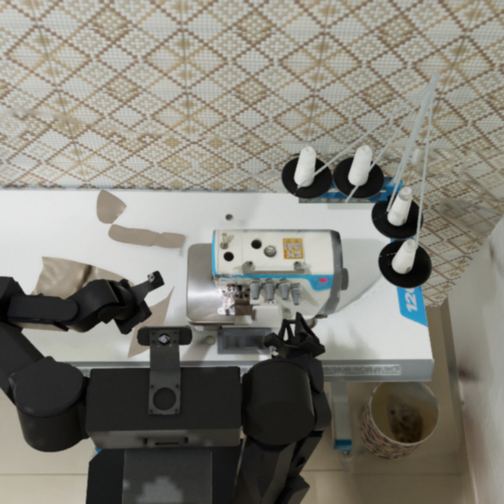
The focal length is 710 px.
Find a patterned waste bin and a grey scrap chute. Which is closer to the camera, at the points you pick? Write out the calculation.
Patterned waste bin: at (384, 422), depth ≈ 248.4 cm
Grey scrap chute: at (245, 342), depth ≈ 190.2 cm
Depths: 190.2 < 248.4
Closer to the camera: grey scrap chute
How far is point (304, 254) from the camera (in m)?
1.633
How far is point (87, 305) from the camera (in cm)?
136.7
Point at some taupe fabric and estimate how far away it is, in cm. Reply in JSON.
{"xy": [108, 205], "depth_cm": 194.8}
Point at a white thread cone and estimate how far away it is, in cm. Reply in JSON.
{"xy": [403, 259], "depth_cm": 166.4}
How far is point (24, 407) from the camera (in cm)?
118.0
